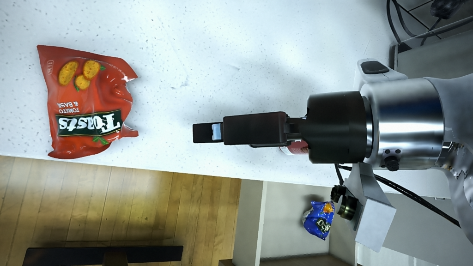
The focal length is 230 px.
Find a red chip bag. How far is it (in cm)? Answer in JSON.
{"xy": [96, 115], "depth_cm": 28.1}
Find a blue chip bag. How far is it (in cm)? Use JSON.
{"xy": [318, 219], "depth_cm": 70.1}
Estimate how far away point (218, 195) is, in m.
1.347
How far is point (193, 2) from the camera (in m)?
0.429
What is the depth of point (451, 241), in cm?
121.8
